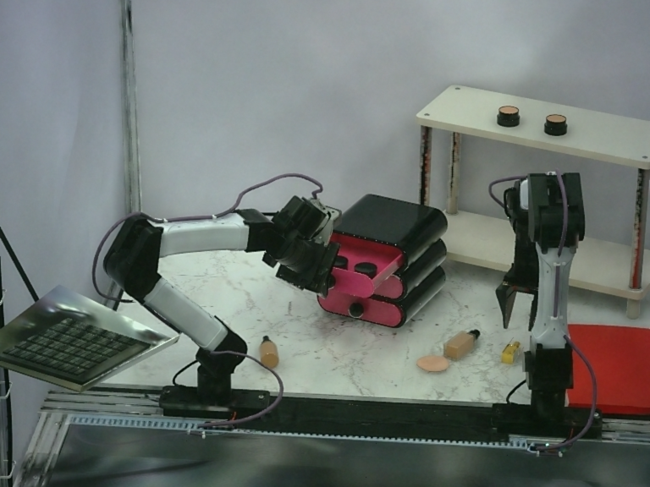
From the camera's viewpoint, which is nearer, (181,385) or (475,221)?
(181,385)

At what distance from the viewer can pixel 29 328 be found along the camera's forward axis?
12.017 feet

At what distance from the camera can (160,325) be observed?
14.833 feet

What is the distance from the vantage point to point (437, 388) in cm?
430.3

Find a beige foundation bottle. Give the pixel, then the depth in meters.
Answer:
(451, 348), 4.387 meters

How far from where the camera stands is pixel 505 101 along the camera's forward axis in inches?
183.73

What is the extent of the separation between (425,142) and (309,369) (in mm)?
561

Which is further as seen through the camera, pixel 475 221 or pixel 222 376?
pixel 475 221

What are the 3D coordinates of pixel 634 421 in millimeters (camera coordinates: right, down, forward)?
(567, 327, 4197)

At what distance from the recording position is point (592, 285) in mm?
4560

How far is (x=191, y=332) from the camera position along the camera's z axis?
4.097 meters

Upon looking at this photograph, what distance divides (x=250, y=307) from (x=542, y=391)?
73.3 cm

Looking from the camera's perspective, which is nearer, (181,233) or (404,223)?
(181,233)

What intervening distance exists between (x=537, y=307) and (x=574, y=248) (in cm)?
30.2

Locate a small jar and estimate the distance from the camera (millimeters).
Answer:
(558, 123), 4498 millimeters

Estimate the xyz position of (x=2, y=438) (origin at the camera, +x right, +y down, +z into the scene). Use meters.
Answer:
(-0.566, 0.343, 4.019)

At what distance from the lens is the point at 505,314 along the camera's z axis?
14.207 ft

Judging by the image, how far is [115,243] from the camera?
4.018 m

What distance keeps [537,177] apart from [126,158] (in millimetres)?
1127
